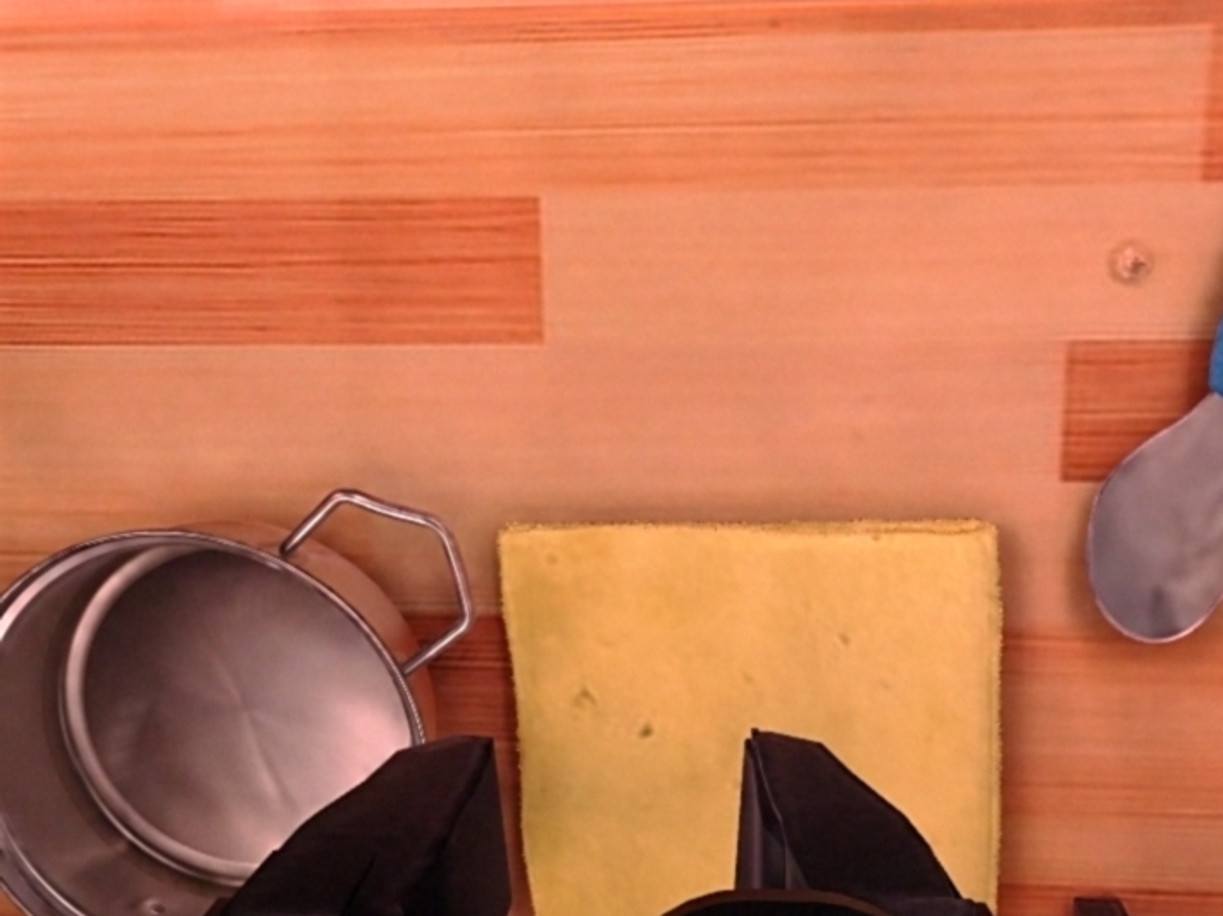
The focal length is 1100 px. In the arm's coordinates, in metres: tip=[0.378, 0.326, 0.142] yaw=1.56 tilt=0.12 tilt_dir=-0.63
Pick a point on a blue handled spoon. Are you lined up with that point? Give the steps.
Blue handled spoon: pixel (1189, 489)
Going straight down, the gripper lands at: (666, 609)
Offset right in the image ~ 0.108 m
Offset up in the image ~ 0.025 m
Image right, in the arm's axes = (cos(yaw), sin(yaw)) = (cos(1.56), sin(1.56)) = (0.011, 1.000)
Image up, in the arm's axes = (-sin(yaw), cos(yaw)) = (-1.000, 0.011)
Move = offset right * image right + offset up * image up = 0.108 * (0.011, 1.000) + 0.025 * (-1.000, 0.011) = (-0.024, 0.108) m
New position = tip + move = (0.378, 0.326) + (-0.024, 0.108) = (0.354, 0.434) m
Distance to move = sqrt((-0.024)**2 + 0.108**2) = 0.111 m
Lined up (within 0.02 m)? 0.111 >= 0.02, so no
